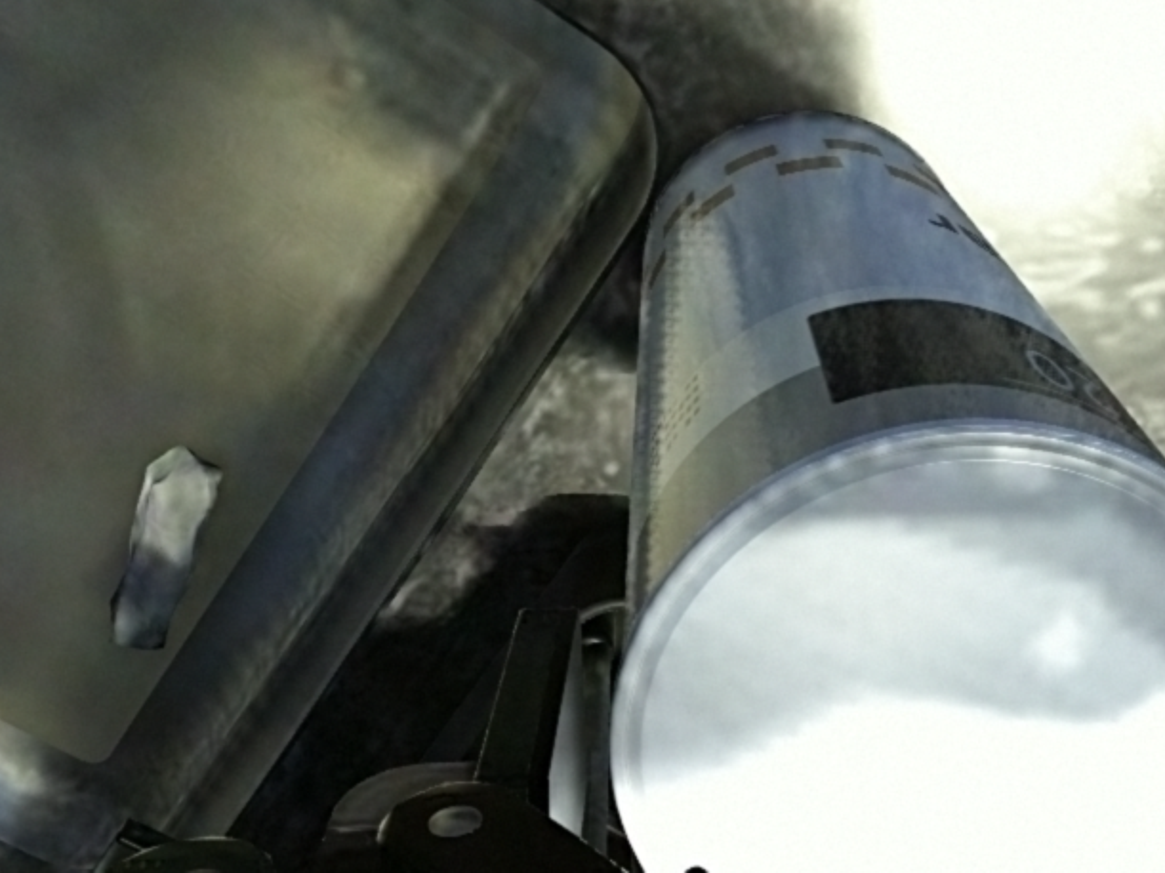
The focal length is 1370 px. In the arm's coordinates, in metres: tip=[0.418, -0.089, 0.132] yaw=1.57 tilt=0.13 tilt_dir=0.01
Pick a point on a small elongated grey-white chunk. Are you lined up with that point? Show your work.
Small elongated grey-white chunk: at (187, 500)
Spot straight below the gripper: (804, 261)
Gap right in the image ~ -0.204 m
Gap up in the image ~ -0.125 m
Image right, in the arm's axes = (cos(yaw), sin(yaw)) = (cos(1.57), sin(1.57)) = (0.001, 1.000)
Image up, in the arm's axes = (-sin(yaw), cos(yaw)) = (-1.000, 0.001)
Move = gap right * image right + gap up * image up = -0.204 * (0.001, 1.000) + (-0.125) * (-1.000, 0.001) = (0.125, -0.204) m
Target = tip + move = (0.418, -0.089) + (0.125, -0.204) = (0.543, -0.293) m
Distance to move = sqrt(0.125**2 + (-0.204)**2) = 0.239 m
Lined up (within 0.02 m)? 0.239 >= 0.02, so no
